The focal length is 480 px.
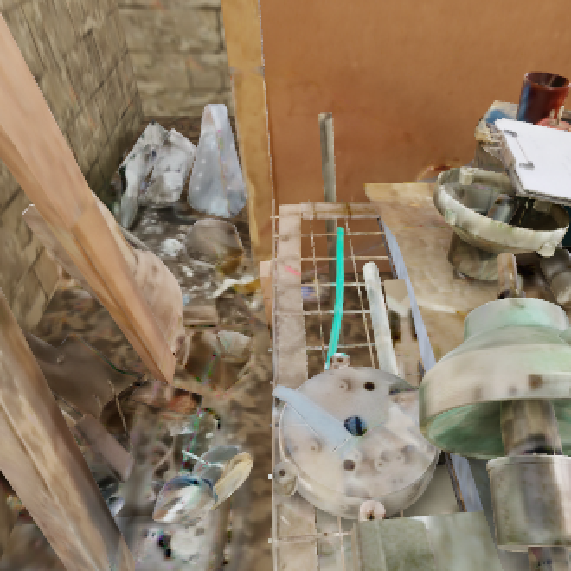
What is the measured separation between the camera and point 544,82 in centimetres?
86.8

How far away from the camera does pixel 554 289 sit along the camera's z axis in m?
0.53

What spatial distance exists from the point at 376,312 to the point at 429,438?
23.1 cm

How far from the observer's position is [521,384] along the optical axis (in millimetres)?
267

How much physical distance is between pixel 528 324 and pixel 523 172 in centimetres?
27.0

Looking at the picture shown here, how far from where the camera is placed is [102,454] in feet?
3.77

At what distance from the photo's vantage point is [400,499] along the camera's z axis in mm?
371

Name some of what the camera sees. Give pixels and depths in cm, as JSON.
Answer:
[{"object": "round grey metal cover", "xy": [384, 471], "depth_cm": 38.1}, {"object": "green motor rotor assembly", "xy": [521, 350], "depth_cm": 28.0}]

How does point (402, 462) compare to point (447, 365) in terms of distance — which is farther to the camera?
point (402, 462)

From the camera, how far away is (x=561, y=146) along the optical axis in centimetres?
61.4

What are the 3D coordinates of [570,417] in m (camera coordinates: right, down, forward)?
(0.214, 0.099, 0.332)

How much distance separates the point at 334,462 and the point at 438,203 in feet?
1.00

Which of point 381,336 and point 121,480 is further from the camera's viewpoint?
point 121,480

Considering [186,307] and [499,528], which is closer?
[499,528]

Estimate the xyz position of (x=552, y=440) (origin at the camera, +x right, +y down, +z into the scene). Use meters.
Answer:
(0.178, 0.103, 0.293)

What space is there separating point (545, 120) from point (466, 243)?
45.4cm

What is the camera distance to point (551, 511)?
25.7cm

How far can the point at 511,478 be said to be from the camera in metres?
0.28
